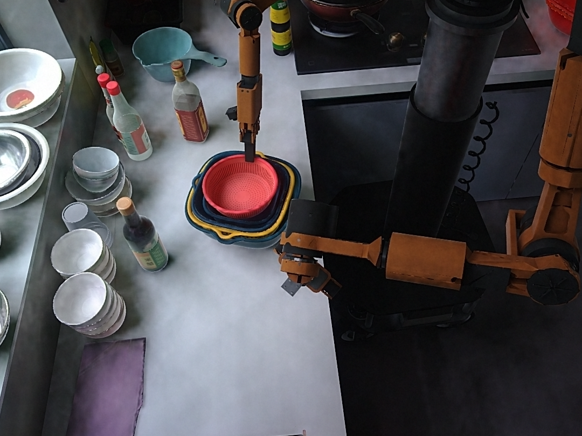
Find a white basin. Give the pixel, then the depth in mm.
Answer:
(9, 76), 1304 mm

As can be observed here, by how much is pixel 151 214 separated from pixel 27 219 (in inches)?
11.66

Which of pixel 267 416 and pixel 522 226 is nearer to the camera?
pixel 522 226

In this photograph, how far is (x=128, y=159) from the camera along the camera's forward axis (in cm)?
144.7

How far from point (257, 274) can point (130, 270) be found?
305 millimetres

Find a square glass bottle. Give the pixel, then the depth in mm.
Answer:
(186,91), 1322 mm

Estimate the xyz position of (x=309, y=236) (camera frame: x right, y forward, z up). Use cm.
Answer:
(2.4, 66.8, -2.3)

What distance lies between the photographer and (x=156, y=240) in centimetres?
117.0

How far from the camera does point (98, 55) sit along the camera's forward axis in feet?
4.897

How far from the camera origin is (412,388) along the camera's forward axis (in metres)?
1.751

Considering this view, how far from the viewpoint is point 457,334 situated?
6.068 ft

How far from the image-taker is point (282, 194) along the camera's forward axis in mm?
1261

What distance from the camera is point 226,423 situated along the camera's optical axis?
41.16 inches

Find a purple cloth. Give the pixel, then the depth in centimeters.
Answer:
[113, 414], 106.1 centimeters

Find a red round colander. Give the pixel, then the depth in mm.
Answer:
(240, 194), 1256 mm

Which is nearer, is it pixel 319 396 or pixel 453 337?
pixel 319 396

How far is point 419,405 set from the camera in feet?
5.646

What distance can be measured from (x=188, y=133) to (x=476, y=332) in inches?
47.67

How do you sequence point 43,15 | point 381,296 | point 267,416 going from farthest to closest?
1. point 381,296
2. point 43,15
3. point 267,416

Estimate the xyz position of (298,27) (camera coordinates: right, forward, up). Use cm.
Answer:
(2.4, 172.8, 62.8)

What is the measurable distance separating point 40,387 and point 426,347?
125.0cm
